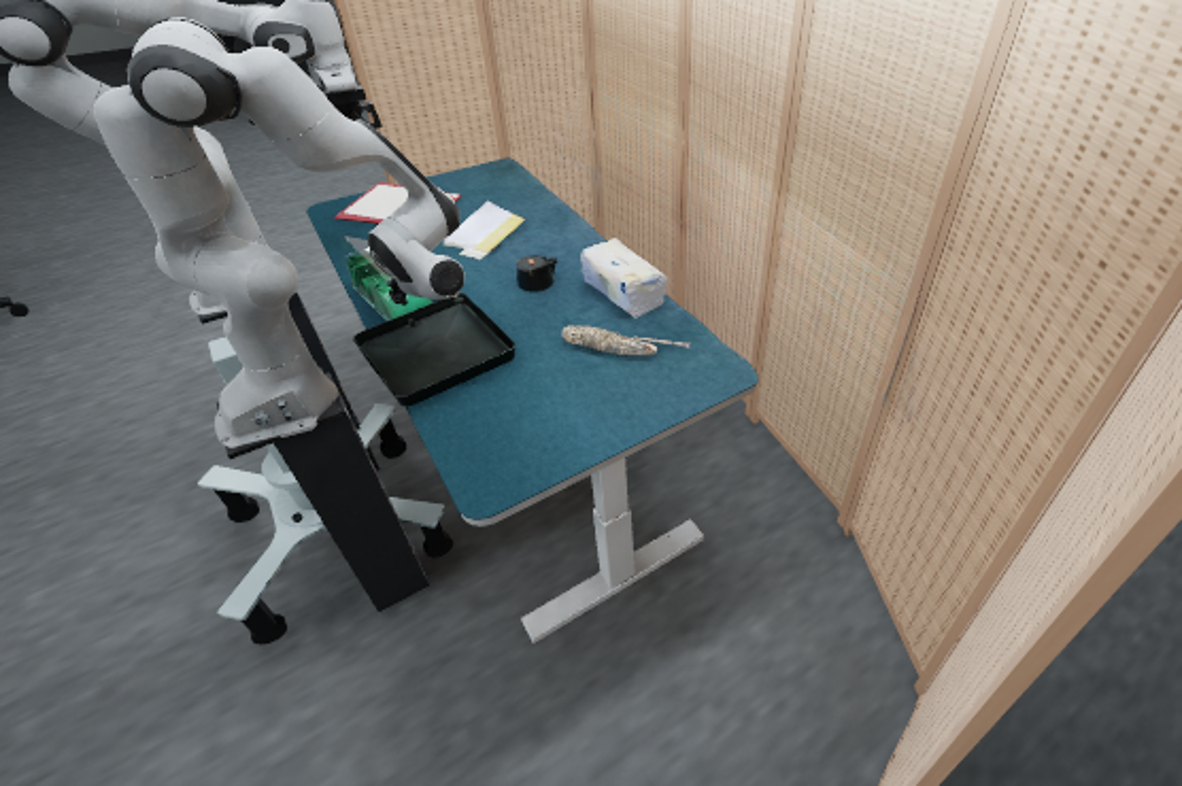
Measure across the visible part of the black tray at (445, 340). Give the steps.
Actual span ≈ 27.6 cm
Edge pixels: (376, 373), (492, 320)
Span in pixels = sqrt((492 - 376)^2 + (373 - 320)^2) = 128 px
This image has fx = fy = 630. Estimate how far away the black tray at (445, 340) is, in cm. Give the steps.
Depth = focal length * actual span / span in pixels = 630 * 27.6 / 128 = 135.8 cm
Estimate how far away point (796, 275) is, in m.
1.760
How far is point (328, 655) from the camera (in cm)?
163.5
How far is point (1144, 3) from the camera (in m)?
0.791
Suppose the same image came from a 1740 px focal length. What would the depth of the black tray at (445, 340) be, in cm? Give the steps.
Depth = focal length * actual span / span in pixels = 1740 * 27.6 / 128 = 375.2 cm
